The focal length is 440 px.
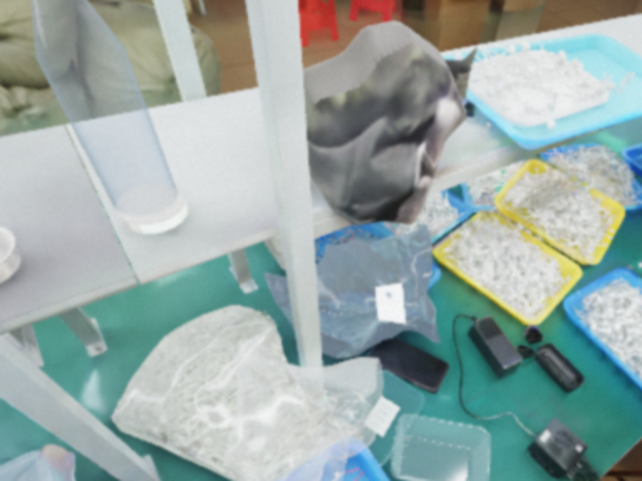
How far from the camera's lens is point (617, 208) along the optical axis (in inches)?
43.72

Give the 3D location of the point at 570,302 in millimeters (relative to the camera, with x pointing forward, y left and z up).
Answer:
(933, -604, -142)

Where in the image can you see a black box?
(562, 448)

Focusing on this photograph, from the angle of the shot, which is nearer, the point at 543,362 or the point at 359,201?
the point at 359,201

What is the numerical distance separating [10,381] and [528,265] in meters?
0.946

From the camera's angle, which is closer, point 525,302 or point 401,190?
point 401,190

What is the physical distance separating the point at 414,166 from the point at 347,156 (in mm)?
88

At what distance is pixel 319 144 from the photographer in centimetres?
52.8

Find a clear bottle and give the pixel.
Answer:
[101, 106]

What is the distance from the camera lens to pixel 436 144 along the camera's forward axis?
1.917ft

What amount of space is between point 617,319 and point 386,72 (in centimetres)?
78.3

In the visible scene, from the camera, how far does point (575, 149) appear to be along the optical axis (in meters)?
1.372

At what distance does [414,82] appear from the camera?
56.7 centimetres

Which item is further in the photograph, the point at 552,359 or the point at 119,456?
the point at 552,359

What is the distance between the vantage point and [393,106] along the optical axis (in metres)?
0.545

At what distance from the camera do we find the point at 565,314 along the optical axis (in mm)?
945

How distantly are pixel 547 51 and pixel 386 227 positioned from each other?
53.9cm

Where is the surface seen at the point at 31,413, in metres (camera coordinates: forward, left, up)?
(0.519, 0.284, -0.182)

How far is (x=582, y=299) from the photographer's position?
956 mm
